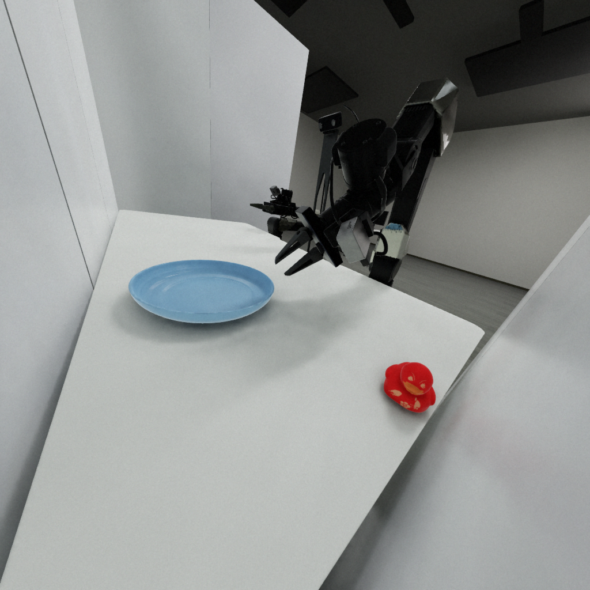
Q: What's the z-distance of the red duck located at 409,381 from the camera? [cm]
A: Approximately 16.9 centimeters.
Q: What's the z-distance of the blue plate located at 234,282 from the camera? [cm]
A: Approximately 35.5 centimeters.
Q: What's the z-distance of point 8,294 from the camera? [cm]
A: Approximately 12.0 centimeters.
Q: What's the z-distance of point 244,377 from the camera? [cm]
A: Approximately 17.8 centimeters.
Q: What's the z-distance of point 41,530 from the camera? [cm]
A: Approximately 8.6 centimeters.
Q: What's the z-distance of point 60,331 from the camera? [cm]
A: Approximately 17.4 centimeters.
Q: Quick check: how far is the red duck located at 409,381 from point 280,248? [cm]
A: roughly 61.7 centimeters
Q: Depth reading at point 127,112? [cm]
A: About 87.2 centimeters from the camera.
